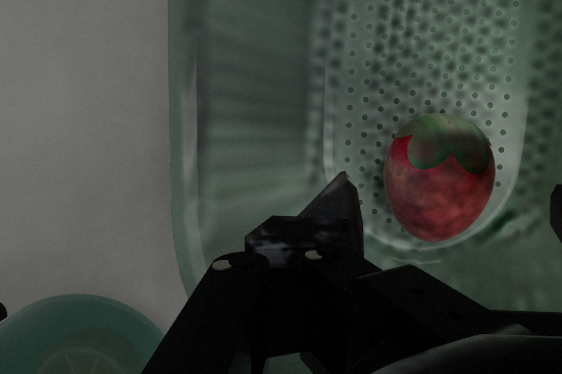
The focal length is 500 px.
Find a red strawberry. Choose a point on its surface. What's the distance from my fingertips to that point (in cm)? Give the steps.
Where the fingertips would meet: pixel (443, 194), depth ≈ 19.9 cm
Red strawberry: pixel (454, 167), depth ≈ 20.0 cm
Ahead = object depth - fingertip depth = 20.0 - 19.9 = 0.1 cm
Right of the fingertips ≈ 0.5 cm
Down from the fingertips ≈ -1.1 cm
Distance = √(ahead² + right² + down²) = √(0.1² + 0.5² + (-1.1)²) = 1.2 cm
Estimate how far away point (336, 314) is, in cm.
10.7
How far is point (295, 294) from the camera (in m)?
0.103
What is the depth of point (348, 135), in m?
0.248
